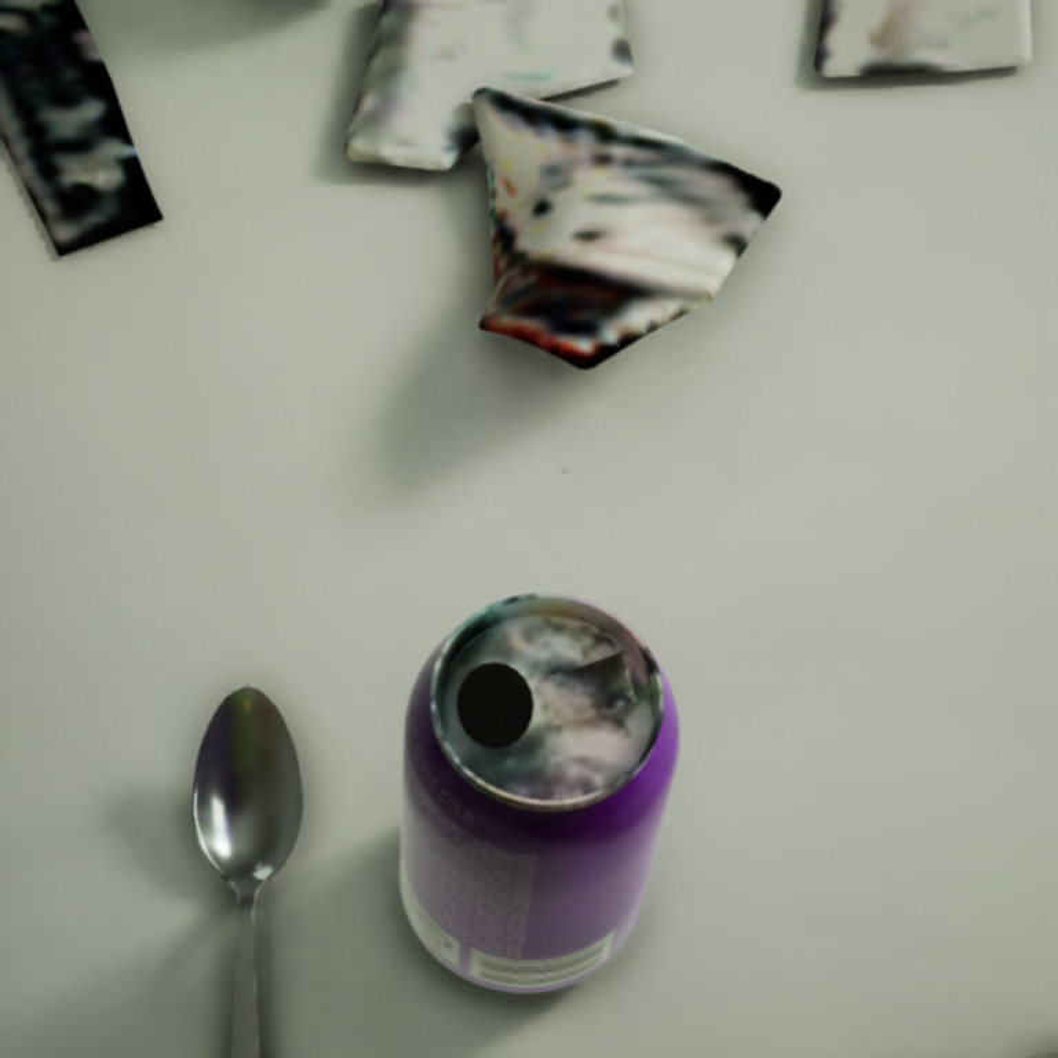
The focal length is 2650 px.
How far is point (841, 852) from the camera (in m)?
0.73
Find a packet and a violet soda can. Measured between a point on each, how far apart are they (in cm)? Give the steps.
Packet: at (577, 194), depth ≈ 80.7 cm
Violet soda can: at (536, 752), depth ≈ 61.3 cm
Difference across the image ≈ 15.4 cm
Depth difference = 80.7 - 61.3 = 19.4 cm
Total distance = sqrt(difference across the image^2 + depth difference^2) = sqrt(15.4^2 + 19.4^2) = 24.8 cm
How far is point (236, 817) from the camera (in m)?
0.72
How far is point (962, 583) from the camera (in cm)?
77.6
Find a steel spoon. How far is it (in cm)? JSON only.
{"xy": [239, 744], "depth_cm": 72.5}
